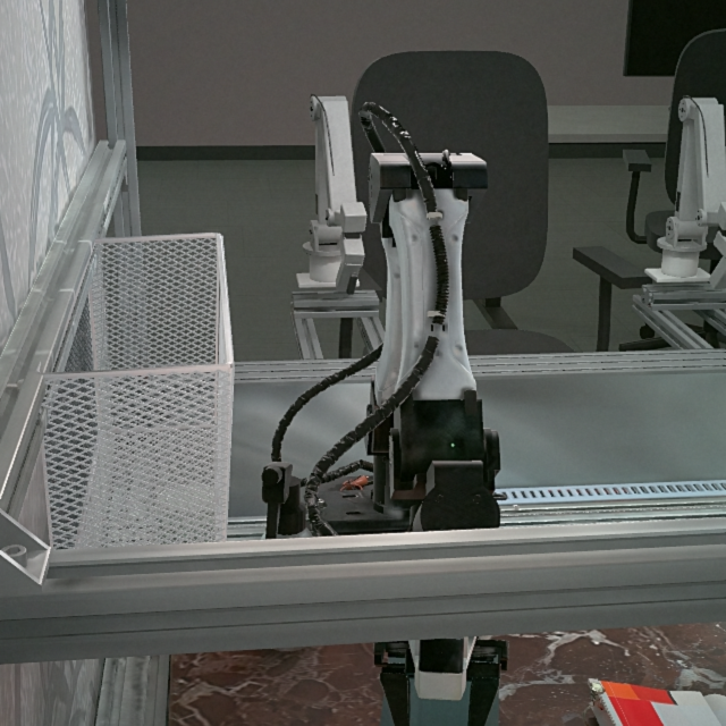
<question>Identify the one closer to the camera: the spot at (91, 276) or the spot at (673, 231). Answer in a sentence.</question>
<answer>Depth-wise, of the spot at (91, 276) and the spot at (673, 231), the nearer is the spot at (91, 276).</answer>
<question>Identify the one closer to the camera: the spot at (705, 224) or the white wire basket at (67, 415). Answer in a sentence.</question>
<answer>Depth-wise, of the spot at (705, 224) and the white wire basket at (67, 415), the nearer is the white wire basket at (67, 415).</answer>
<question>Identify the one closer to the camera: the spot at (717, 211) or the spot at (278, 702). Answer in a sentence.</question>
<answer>Depth-wise, of the spot at (717, 211) and the spot at (278, 702), the nearer is the spot at (278, 702).</answer>
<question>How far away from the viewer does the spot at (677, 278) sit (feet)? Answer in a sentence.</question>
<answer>In camera coordinates, the spot at (677, 278) has a depth of 6.8 feet.</answer>
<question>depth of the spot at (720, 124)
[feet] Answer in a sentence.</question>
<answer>In camera coordinates, the spot at (720, 124) has a depth of 6.4 feet.</answer>
